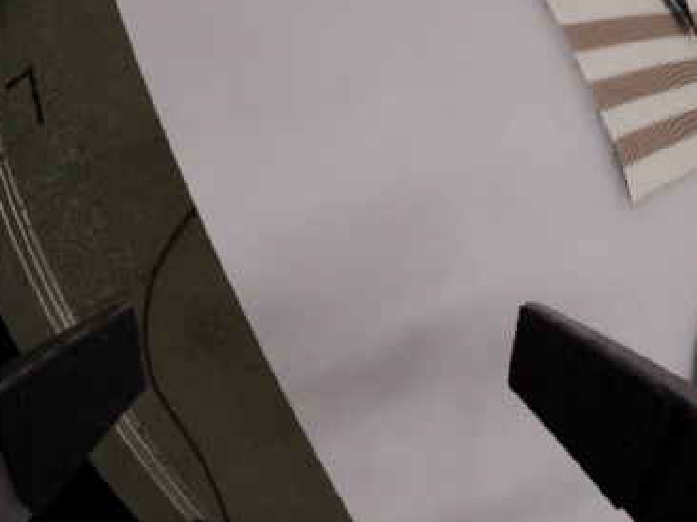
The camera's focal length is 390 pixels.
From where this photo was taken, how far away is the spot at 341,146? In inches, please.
4.6 inches.
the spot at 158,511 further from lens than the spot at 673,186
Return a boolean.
True
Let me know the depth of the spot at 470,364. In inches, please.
5.3 inches.
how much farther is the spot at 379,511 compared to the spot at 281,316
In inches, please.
0.9 inches.
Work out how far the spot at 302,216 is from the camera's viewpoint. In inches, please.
4.7 inches.
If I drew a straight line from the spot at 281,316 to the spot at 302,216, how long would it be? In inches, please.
1.3 inches.
